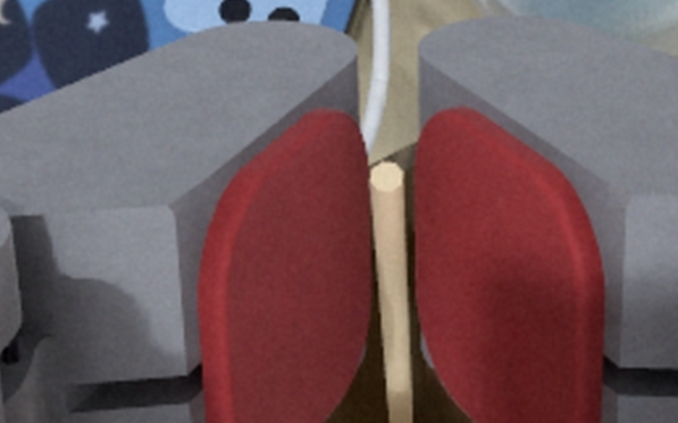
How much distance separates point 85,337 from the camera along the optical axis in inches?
5.22

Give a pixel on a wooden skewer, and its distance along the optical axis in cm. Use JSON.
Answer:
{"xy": [392, 224], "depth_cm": 15.6}

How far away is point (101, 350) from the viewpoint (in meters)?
0.133

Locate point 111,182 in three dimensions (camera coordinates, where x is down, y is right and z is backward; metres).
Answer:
(-0.002, -0.019, -0.132)

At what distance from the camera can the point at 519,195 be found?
0.455 ft

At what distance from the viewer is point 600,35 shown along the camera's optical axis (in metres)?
0.161

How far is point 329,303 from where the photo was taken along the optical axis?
0.154 meters

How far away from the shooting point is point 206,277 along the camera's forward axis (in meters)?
0.134

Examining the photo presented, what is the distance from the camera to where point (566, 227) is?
0.435 feet

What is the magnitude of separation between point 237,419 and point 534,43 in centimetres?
4.9

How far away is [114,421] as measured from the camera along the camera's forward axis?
0.136 meters

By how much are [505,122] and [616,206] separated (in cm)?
1.8

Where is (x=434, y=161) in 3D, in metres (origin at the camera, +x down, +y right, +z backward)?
(-0.005, 0.009, -0.153)
